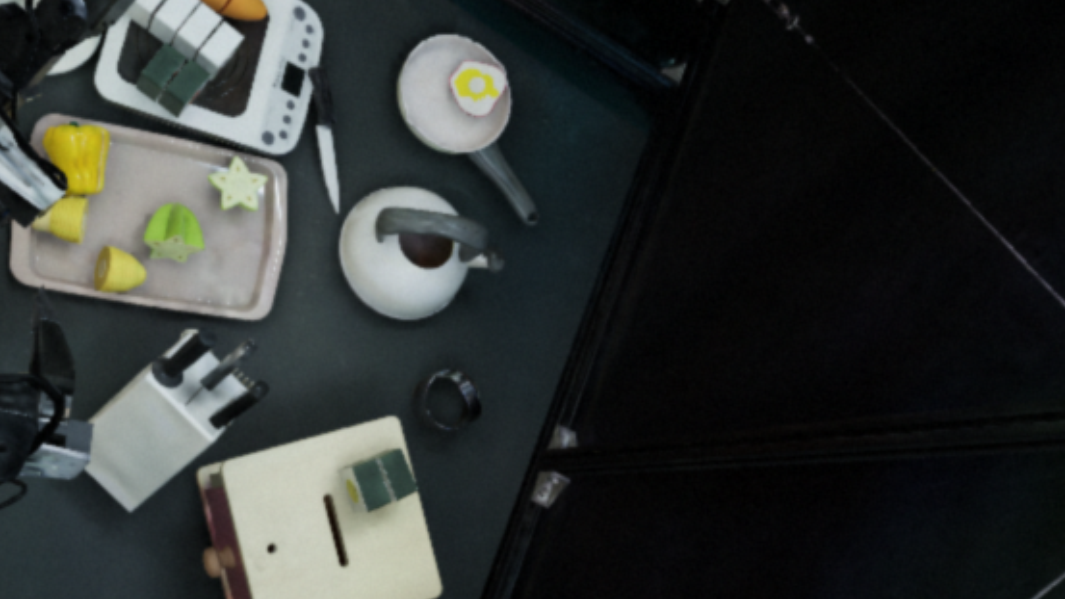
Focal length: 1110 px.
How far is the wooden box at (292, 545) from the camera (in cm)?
86.8
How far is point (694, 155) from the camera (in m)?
1.128
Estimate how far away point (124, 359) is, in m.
0.929
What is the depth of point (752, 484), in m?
0.788
